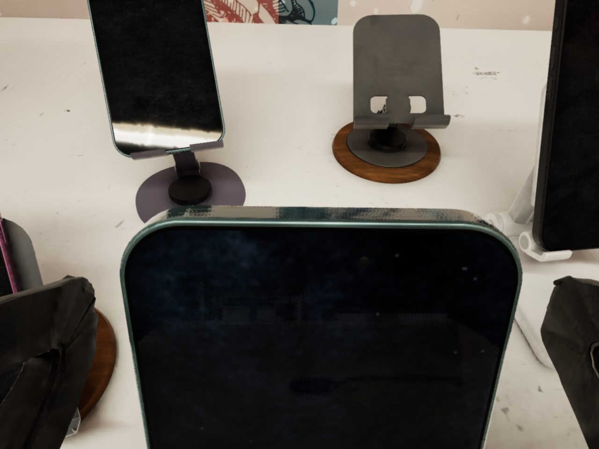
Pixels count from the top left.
### Give me the range from the camera to the round phone stand at 399,145. Use m. Tell me briefly.
Estimated at 0.370 m.

### What is the distance between the camera and pixel 71,281? Use m. Tell me briefly.
Around 0.076 m.

### delta depth pixel 330,35 vs pixel 202,80? Use m. Tell me briefly.
Looks like 0.298 m.

### i need the depth for pixel 252,438
Use m. Tell me briefly.
Somewhere near 0.090 m.

### Need to know how much deeper pixel 184,13 is than pixel 364,230. Use m. Tell me briefly.
Approximately 0.212 m.

